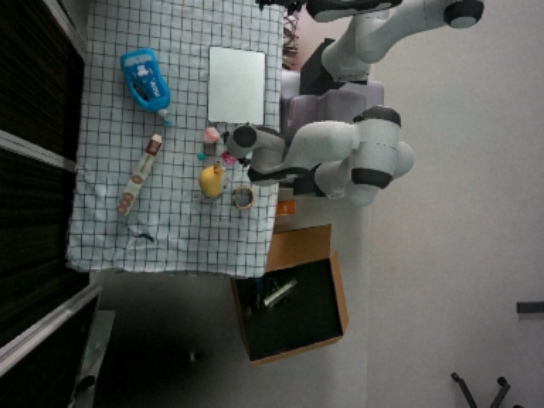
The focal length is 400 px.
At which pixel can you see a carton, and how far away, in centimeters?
(318,278), 199.2 centimeters

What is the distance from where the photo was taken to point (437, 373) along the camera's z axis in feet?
8.11

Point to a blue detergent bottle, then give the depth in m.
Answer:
[146,63], 1.460 m

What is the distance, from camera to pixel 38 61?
51.34 inches

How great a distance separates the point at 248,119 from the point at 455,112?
5.299ft

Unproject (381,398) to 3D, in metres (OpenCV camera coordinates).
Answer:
(0.678, 1.196, 2.391)

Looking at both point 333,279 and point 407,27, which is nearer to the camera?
point 407,27

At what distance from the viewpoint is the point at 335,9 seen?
1.04m

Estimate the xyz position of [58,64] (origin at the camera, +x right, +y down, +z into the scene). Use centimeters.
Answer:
(-77.6, -51.1, 149.5)

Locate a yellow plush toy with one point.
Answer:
(208, 179)

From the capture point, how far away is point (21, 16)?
1169 millimetres

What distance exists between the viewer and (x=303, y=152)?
1.05 m

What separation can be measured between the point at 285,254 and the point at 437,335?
1.29 metres

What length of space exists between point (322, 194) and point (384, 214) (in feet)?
3.00

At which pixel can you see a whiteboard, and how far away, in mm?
(242, 104), 1584 mm

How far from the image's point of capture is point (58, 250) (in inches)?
59.82

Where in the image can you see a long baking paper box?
(135,179)

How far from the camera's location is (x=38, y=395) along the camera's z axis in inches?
54.98

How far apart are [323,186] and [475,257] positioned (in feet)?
5.02

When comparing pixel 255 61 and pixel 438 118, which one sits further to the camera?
pixel 438 118

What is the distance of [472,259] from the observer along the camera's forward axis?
2533 millimetres
